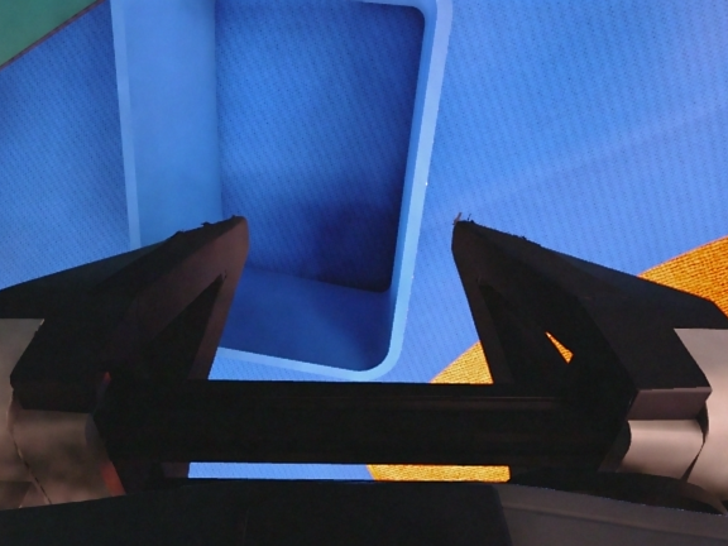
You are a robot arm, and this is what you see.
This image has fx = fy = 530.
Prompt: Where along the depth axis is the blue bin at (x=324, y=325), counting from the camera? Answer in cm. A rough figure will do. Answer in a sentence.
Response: The blue bin at (x=324, y=325) lies at roughly 27 centimeters from the camera.

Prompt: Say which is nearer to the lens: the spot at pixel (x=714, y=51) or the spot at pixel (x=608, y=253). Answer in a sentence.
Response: Of the spot at pixel (x=714, y=51) and the spot at pixel (x=608, y=253), the one in front from the camera's view is the spot at pixel (x=714, y=51).

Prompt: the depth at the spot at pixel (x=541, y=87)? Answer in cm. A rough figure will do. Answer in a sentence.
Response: Looking through the camera, the spot at pixel (x=541, y=87) is about 25 centimeters away.

